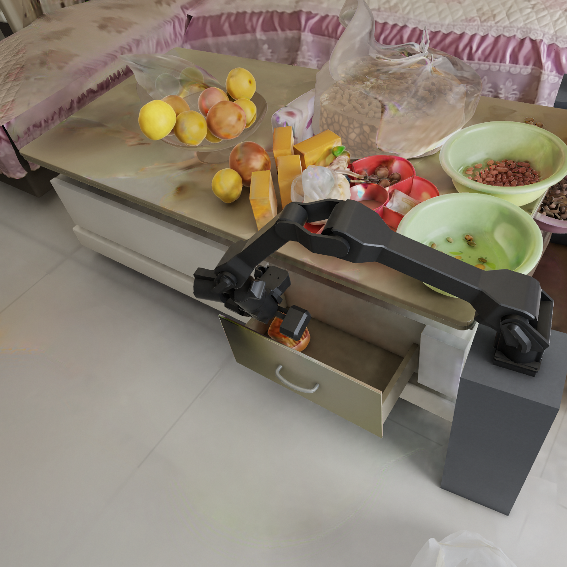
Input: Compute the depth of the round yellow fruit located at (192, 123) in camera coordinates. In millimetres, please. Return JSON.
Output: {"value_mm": 1142}
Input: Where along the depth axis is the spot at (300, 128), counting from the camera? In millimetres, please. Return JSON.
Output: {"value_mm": 1250}
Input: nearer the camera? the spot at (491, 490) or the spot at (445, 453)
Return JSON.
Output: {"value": "spot at (491, 490)"}
